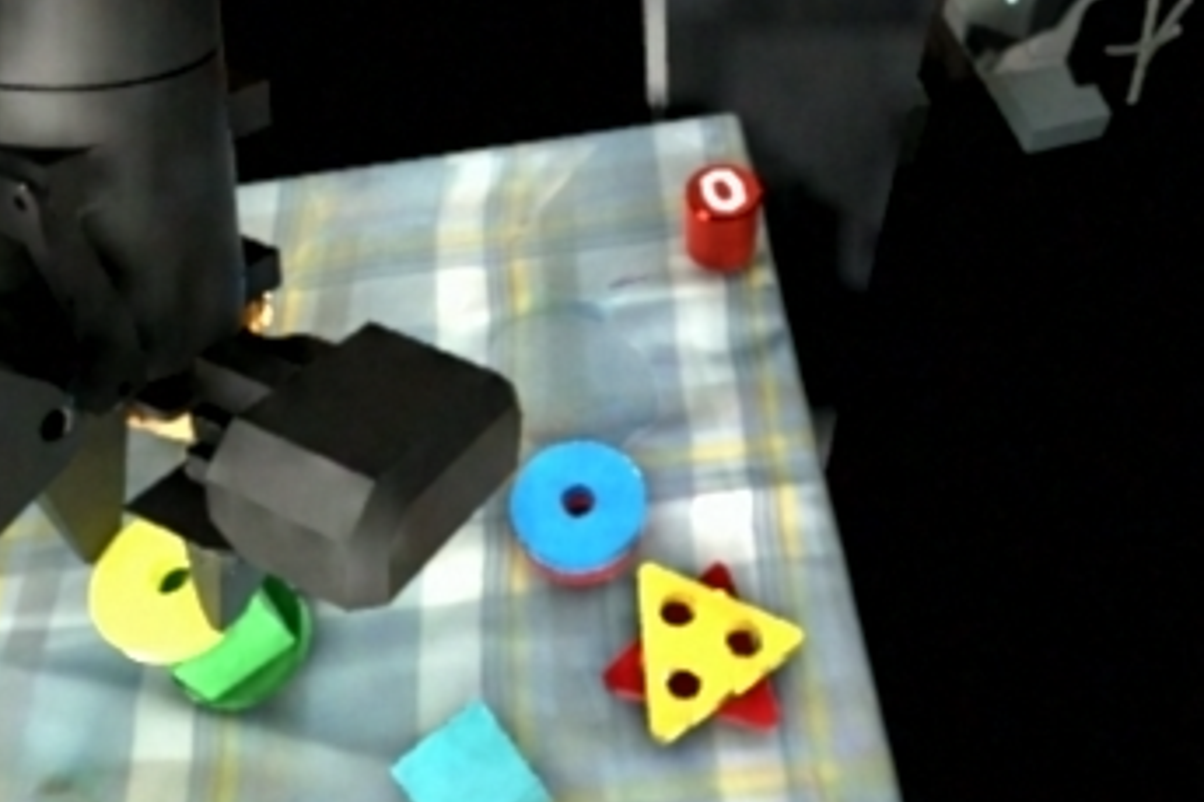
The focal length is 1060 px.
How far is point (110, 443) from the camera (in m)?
0.294
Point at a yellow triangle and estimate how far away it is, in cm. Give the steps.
Location: (680, 646)
Edges: (647, 653), (801, 642)
Span in pixels = √((801 - 647)² + (653 - 642)²) = 154 px
True span ≈ 4.6 cm
Depth = focal length · true span / span in pixels = 1060 · 4.6 / 154 = 31.7 cm
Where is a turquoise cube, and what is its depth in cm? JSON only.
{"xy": [474, 793], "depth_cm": 28.7}
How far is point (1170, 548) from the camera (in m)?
1.123
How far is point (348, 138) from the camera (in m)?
1.176
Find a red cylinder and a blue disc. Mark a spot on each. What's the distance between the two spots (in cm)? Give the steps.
Red cylinder: at (733, 211), depth ≈ 38.4 cm
Blue disc: at (621, 520), depth ≈ 34.1 cm
Offset across the image ≈ 11.4 cm
Depth offset = 38.4 - 34.1 = 4.3 cm
Straight-line distance = √(offset across the image² + depth offset²) = √(11.4² + 4.3²) = 12.2 cm
